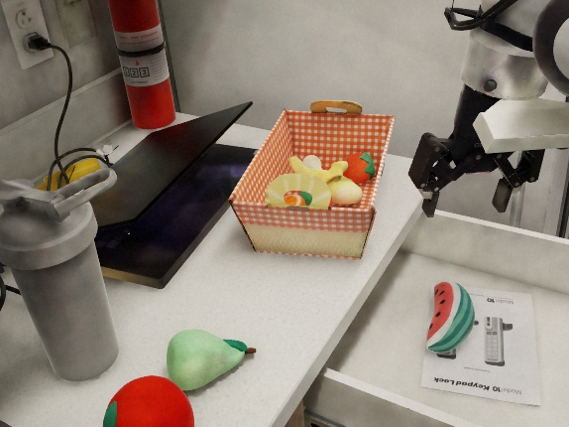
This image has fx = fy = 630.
the watermelon plush toy at (450,313)_width: 6 cm
closer to camera (the shaker bottle at (67,320) vs the watermelon plush toy at (450,313)): the shaker bottle
